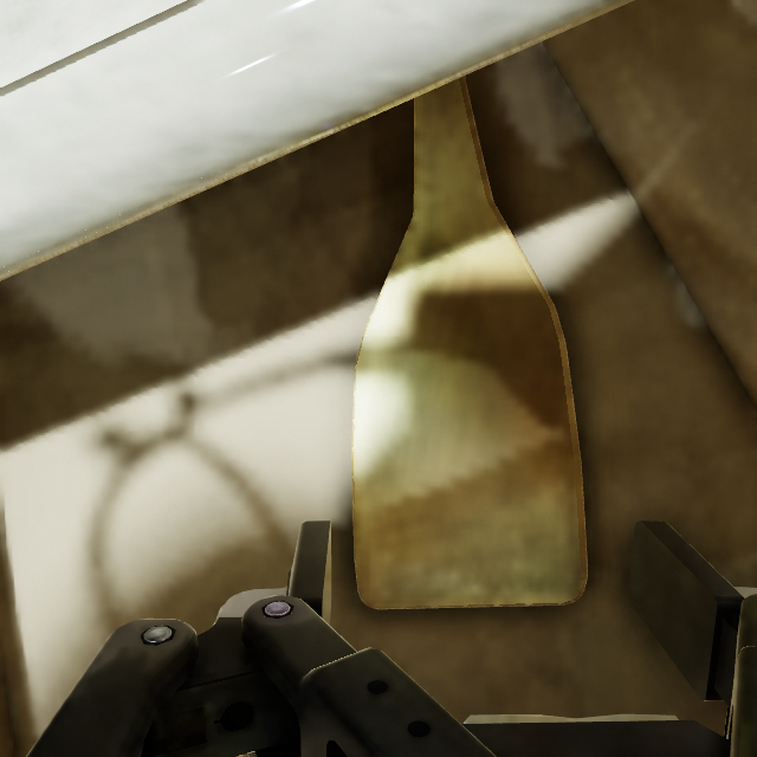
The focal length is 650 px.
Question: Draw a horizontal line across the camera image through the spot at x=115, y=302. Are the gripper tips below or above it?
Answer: below

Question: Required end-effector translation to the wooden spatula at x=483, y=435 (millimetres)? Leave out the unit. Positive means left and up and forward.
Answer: [-4, 23, 16]

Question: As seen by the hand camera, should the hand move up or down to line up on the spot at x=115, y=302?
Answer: up

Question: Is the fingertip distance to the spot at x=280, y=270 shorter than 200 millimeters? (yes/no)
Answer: yes

